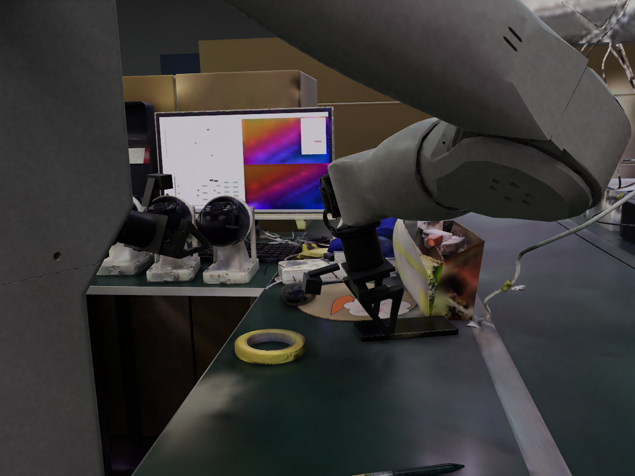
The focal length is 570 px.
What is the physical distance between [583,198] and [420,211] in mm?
189

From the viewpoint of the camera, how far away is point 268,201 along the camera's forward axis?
5.014ft

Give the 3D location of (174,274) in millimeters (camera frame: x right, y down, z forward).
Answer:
(-307, 79, 1234)

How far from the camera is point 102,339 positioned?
6.308 feet

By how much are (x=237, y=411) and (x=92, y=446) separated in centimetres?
17.0

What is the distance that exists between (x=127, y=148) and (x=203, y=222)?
0.592m

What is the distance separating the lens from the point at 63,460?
540 mm

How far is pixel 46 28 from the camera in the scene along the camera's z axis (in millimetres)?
484

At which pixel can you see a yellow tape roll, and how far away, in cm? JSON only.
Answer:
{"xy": [287, 353], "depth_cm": 80.8}

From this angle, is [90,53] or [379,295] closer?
[90,53]

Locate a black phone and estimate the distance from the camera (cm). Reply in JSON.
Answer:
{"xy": [409, 325], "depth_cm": 92.0}

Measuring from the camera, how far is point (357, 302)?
1.061m

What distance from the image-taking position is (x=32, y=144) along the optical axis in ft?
1.595

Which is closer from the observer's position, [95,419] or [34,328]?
[34,328]

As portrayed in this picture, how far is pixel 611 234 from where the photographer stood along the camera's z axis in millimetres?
1624

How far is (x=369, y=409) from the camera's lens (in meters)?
0.676

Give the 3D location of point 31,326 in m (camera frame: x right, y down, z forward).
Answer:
(-0.251, 0.077, 0.503)

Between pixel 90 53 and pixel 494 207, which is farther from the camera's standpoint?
pixel 90 53

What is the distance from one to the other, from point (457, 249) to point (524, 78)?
2.182ft
